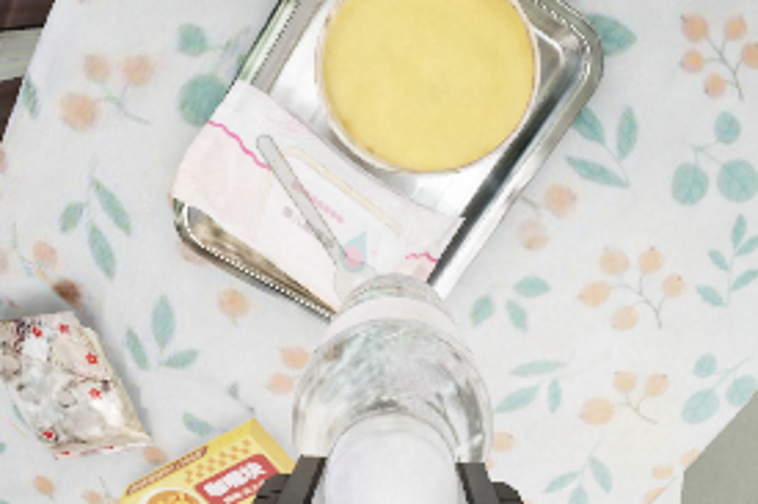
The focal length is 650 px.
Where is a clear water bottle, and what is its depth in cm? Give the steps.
Position in the image: (409, 359)
Edge pixels: (309, 363), (482, 369)
Apparent size = √((482 − 309)² + (369 − 363)²) = 173 px
Actual size ≈ 4.8 cm
Distance from the camera = focal length × actual size / apparent size = 650 × 4.8 / 173 = 18.0 cm
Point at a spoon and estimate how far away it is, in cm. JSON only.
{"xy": [345, 274], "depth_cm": 38.3}
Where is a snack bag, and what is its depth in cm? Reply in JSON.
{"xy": [86, 414], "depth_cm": 44.5}
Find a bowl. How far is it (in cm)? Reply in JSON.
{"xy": [420, 108], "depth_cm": 33.7}
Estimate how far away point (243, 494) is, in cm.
49.2
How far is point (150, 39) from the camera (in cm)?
36.0
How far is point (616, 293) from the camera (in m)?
0.440
